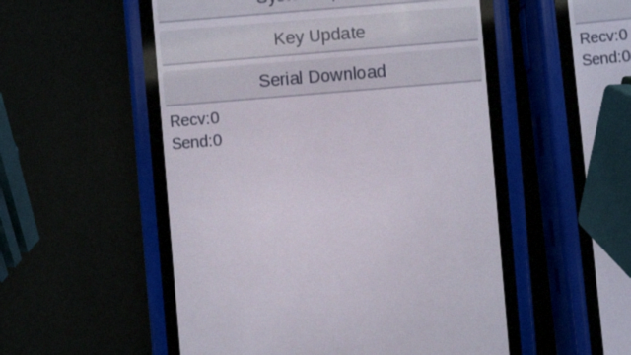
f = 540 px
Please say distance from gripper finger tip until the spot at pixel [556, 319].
7.9 cm
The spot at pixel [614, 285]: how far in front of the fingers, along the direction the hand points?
1.9 cm
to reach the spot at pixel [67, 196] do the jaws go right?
nope
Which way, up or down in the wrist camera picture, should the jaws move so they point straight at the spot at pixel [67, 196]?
down
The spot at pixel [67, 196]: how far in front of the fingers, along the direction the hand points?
5.8 cm
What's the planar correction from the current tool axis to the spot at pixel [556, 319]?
right by 5.7 cm, then down by 4.9 cm
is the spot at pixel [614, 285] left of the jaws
nope
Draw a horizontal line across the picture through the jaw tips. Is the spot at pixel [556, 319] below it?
yep
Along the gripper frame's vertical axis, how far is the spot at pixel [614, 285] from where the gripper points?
down by 3.7 cm
